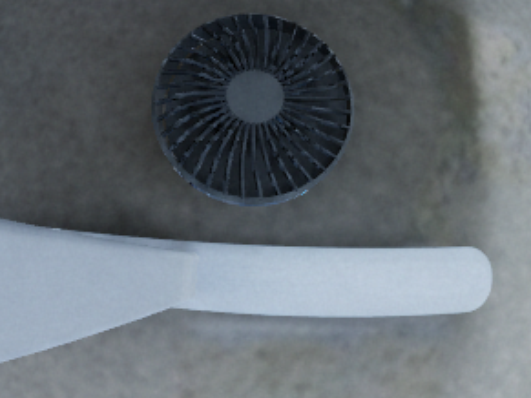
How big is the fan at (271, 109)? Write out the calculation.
Real span ≈ 20.6 cm
Opposite edges: (151, 109), (354, 109)
Span in the image = 354 - 151 = 203 px
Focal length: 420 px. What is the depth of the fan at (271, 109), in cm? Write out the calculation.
Distance = focal length · real span / span in the image = 420 · 20.6 / 203 = 42.6 cm
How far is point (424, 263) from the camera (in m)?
0.41
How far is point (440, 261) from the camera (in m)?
0.41
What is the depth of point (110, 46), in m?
0.54
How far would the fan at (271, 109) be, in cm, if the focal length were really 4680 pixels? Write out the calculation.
Distance = focal length · real span / span in the image = 4680 · 20.6 / 203 = 474.9 cm
